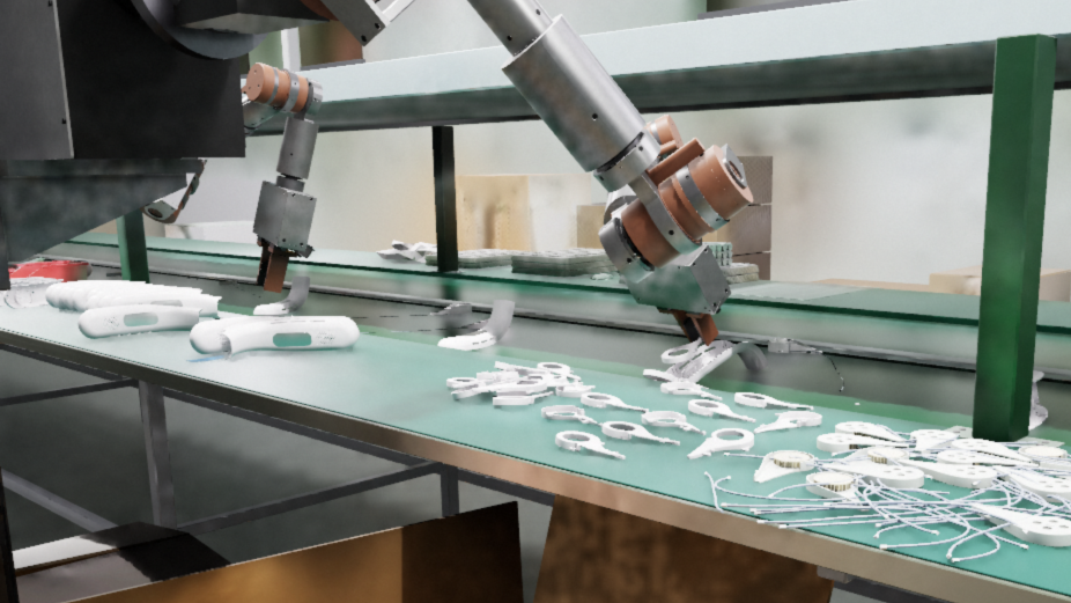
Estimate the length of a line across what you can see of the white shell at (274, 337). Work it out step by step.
Physical span ≈ 19.3 cm
Edge pixels: (230, 341), (357, 330)
Span in pixels = √((357 - 230)² + (341 - 330)²) = 127 px
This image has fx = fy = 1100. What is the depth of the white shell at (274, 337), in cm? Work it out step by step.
Depth = focal length · physical span / span in pixels = 1100 · 19.3 / 127 = 167.2 cm
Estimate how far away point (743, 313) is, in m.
2.276
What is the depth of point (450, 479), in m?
3.226
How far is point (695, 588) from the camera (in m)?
1.205
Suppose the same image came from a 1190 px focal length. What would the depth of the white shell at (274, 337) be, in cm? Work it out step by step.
Depth = focal length · physical span / span in pixels = 1190 · 19.3 / 127 = 180.8 cm
